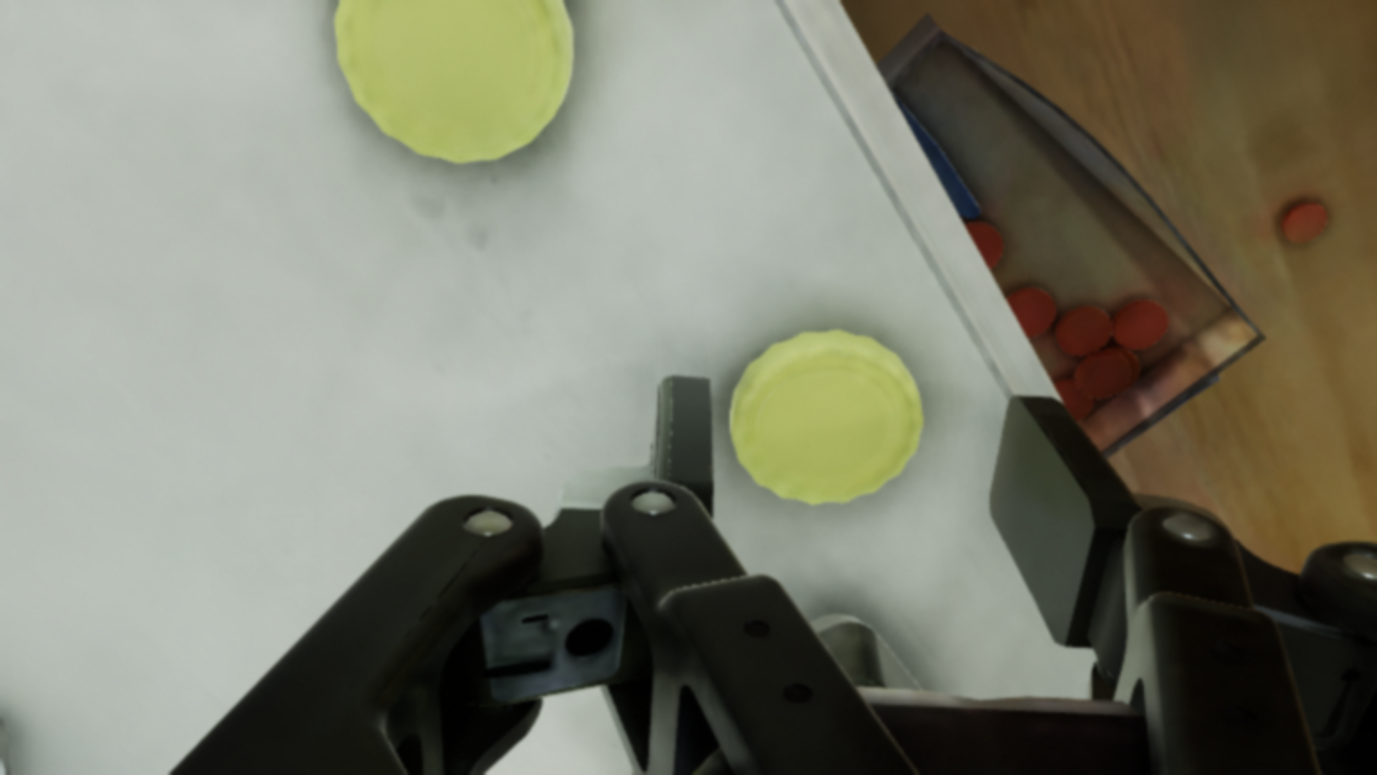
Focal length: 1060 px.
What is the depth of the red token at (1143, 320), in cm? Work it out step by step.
True size ≈ 3.2 cm
Edges: (1120, 344), (1159, 305)
Size in the image = √((1159 - 1120)² + (344 - 305)²) = 55 px
Depth = focal length × true size / size in the image = 1060 × 3.2 / 55 = 61.7 cm
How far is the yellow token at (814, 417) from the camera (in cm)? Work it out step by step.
True size ≈ 3.2 cm
Edges: (730, 423), (921, 410)
Size in the image = √((921 - 730)² + (423 - 410)²) = 191 px
Depth = focal length × true size / size in the image = 1060 × 3.2 / 191 = 17.8 cm
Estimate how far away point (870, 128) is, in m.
0.16
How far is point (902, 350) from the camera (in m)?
0.18
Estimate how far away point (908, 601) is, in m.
0.21
